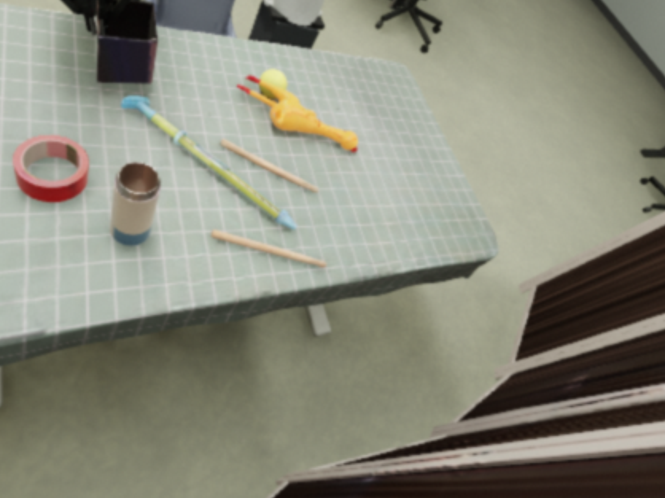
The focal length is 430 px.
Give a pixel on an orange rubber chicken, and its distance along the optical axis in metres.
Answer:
[296,115], 0.959 metres

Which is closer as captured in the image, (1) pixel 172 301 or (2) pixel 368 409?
(1) pixel 172 301

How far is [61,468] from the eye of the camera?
1.13 metres

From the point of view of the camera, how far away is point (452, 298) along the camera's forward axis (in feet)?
6.63

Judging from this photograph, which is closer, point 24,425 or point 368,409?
point 24,425

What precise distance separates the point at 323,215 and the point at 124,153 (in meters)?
0.41

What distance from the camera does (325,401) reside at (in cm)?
152.9

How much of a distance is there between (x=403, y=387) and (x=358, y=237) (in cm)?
94.5

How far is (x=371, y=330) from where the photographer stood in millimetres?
1746

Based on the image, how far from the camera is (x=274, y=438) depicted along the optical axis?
1.40 m

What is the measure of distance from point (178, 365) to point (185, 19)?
1029 mm

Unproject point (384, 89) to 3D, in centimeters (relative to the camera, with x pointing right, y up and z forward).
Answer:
(15.4, 47.2, 126.1)

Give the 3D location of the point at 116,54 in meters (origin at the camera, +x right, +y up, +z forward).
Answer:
(-0.381, 0.344, 0.735)

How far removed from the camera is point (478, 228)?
3.782 ft

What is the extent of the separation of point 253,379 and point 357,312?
50.1 cm

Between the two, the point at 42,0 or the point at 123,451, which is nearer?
the point at 123,451

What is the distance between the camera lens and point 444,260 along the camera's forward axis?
1043 millimetres

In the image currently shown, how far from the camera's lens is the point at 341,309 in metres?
1.73

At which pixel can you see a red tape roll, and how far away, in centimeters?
(45,194), 67.3 centimeters
